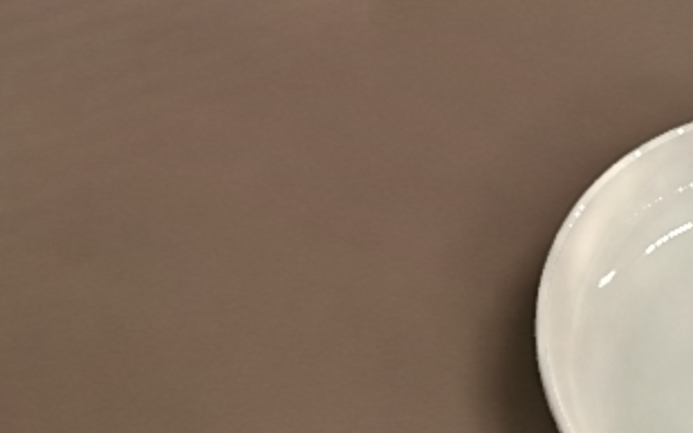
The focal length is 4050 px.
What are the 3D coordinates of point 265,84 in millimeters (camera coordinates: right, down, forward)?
(-26, -43, 1329)

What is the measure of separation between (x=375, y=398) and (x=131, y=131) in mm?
125

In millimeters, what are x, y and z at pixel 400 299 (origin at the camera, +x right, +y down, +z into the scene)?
(17, 26, 1286)

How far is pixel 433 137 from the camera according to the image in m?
1.326

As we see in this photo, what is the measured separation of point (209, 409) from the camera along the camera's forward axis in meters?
1.251

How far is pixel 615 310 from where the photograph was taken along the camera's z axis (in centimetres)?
128.9

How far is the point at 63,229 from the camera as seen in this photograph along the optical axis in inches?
50.53

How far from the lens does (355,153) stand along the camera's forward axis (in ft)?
4.322

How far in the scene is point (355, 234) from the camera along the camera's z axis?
4.260 ft

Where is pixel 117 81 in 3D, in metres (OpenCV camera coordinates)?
(-0.075, -0.044, 1.321)

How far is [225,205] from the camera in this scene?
1298mm

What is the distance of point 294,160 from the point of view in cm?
131.2

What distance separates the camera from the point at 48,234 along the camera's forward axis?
1.282 metres
